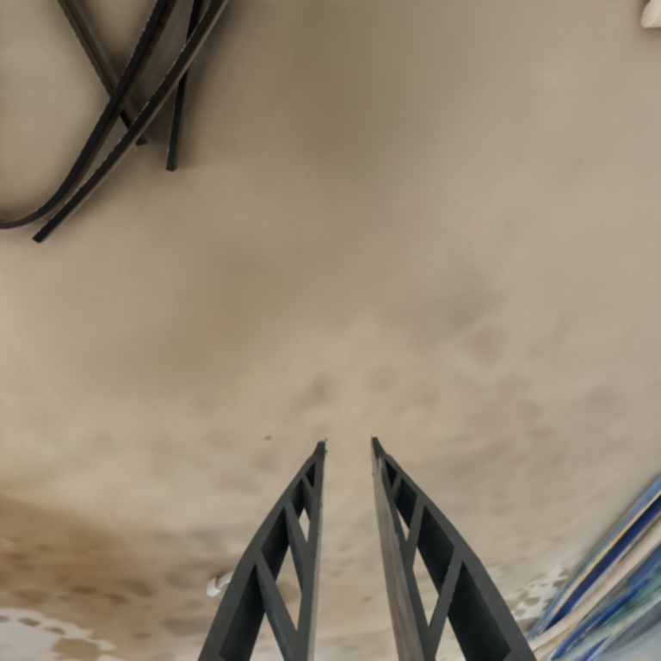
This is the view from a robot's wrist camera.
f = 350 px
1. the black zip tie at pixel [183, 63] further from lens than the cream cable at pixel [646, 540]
No.
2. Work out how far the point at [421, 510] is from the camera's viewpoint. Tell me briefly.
7.9 cm.
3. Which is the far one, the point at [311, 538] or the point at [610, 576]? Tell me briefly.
The point at [610, 576] is deeper.
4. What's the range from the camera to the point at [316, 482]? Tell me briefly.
Approximately 8.8 cm.
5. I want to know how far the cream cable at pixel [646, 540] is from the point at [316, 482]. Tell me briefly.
I get 28.1 cm.
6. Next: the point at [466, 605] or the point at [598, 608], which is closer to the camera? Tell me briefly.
The point at [466, 605], I think.
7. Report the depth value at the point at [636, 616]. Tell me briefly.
29.6 cm from the camera.
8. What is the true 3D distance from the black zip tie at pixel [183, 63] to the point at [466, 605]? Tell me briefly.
It comes to 13.2 cm.
